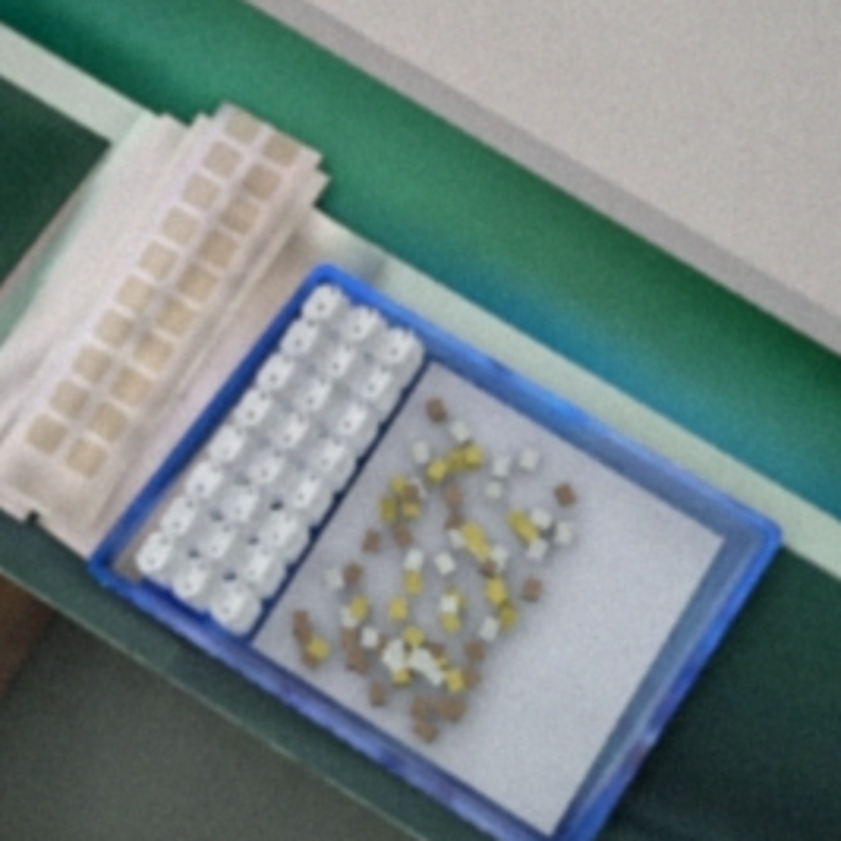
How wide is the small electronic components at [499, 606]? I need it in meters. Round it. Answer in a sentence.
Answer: The width across the small electronic components at [499, 606] works out to 0.3 m.
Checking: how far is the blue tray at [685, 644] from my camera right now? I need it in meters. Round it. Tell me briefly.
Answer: The blue tray at [685, 644] sits 1.4 m from the camera.
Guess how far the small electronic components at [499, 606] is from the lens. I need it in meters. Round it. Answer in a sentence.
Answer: The z-distance from the camera to the small electronic components at [499, 606] is 1.4 m.
